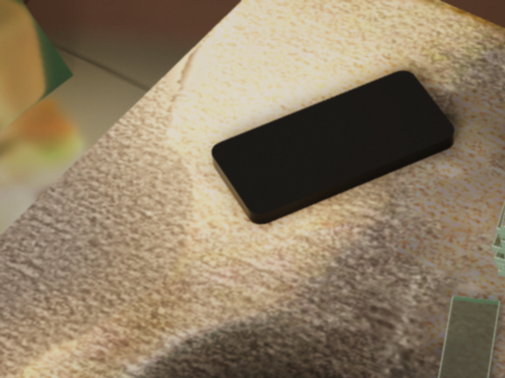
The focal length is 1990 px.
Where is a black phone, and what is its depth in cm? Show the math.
Position in the image: (312, 143)
Opposite edges: (228, 188), (437, 105)
Span in pixels = sqrt((437 - 228)^2 + (188 - 105)^2) = 225 px
True span: about 15.4 cm
Distance from the camera = focal length * true span / span in pixels = 1990 * 15.4 / 225 = 136.2 cm
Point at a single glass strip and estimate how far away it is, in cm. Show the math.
Position in the image: (469, 369)
Opposite edges: (442, 353), (491, 360)
Span in pixels = sqrt((491 - 442)^2 + (360 - 353)^2) = 49 px
True span: about 3.0 cm
Distance from the camera = focal length * true span / span in pixels = 1990 * 3.0 / 49 = 121.8 cm
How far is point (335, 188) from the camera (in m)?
1.29
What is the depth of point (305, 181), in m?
1.30
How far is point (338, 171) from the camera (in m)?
1.30
